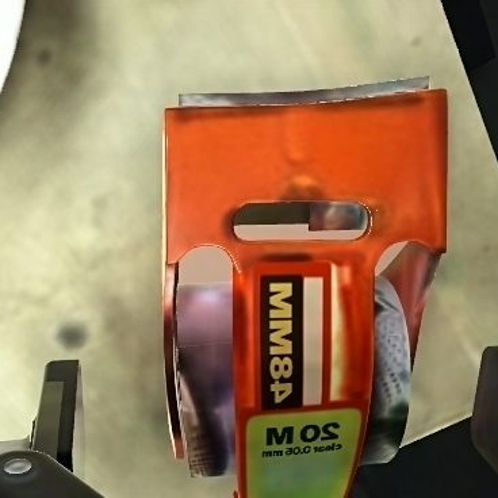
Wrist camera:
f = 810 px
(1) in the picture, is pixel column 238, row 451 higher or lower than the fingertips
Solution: lower
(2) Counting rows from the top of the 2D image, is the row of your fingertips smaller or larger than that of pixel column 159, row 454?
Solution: smaller
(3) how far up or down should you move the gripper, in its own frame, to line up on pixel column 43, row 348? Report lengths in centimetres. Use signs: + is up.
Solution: -1.9
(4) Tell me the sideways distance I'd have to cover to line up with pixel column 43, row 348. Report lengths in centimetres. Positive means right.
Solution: -5.2
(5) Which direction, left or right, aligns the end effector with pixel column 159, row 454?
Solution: left
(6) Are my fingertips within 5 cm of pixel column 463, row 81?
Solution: no
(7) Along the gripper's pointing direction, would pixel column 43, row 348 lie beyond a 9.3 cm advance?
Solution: no
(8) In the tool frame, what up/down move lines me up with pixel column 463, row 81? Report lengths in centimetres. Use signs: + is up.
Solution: 5.3
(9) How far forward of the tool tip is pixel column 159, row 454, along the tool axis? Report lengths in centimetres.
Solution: 6.0
